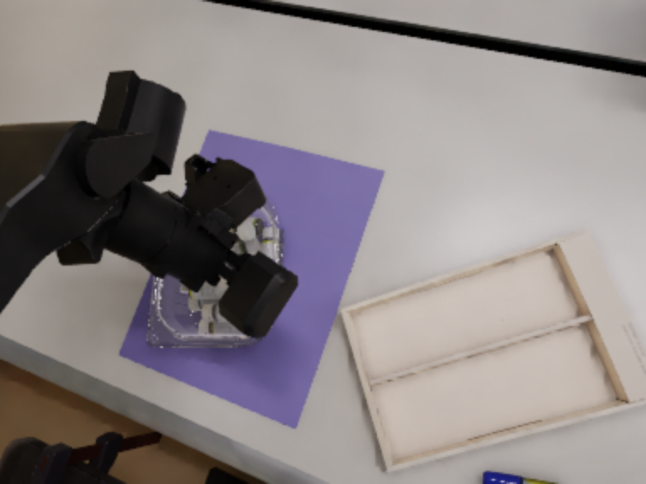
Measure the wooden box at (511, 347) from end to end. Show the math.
Real size ≈ 28.7 cm
Edge pixels: (363, 391), (627, 313)
Apparent size = √((627 - 363)² + (391 - 313)²) = 275 px
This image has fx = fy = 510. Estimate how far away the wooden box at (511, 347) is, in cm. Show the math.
Depth = focal length × real size / apparent size = 510 × 28.7 / 275 = 53.2 cm
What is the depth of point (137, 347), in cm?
65.6
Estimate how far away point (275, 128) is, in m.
0.691
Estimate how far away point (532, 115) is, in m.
0.616
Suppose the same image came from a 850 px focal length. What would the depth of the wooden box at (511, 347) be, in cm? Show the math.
Depth = focal length × real size / apparent size = 850 × 28.7 / 275 = 88.7 cm
